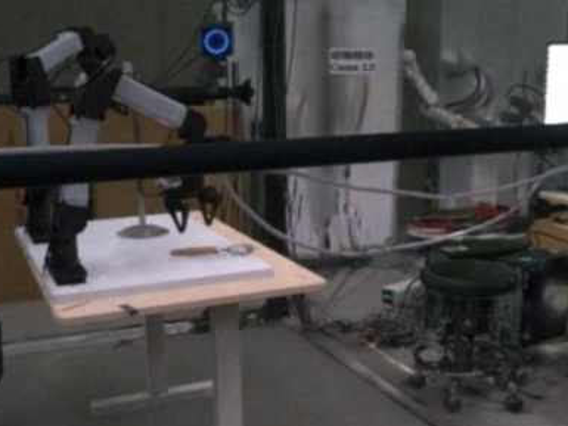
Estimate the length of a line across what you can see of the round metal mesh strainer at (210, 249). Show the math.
Real span ≈ 20.3 cm
Opposite edges: (174, 249), (255, 249)
Apparent span = 255 - 174 = 81 px
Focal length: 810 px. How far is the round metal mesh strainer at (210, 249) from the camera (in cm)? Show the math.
Distance from the camera = focal length · real span / apparent span = 810 · 20.3 / 81 = 203.0 cm
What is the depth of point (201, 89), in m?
3.123
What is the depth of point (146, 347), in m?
2.602
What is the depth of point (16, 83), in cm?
215.9
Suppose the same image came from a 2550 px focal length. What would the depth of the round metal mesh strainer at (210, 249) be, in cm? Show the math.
Distance from the camera = focal length · real span / apparent span = 2550 · 20.3 / 81 = 639.1 cm
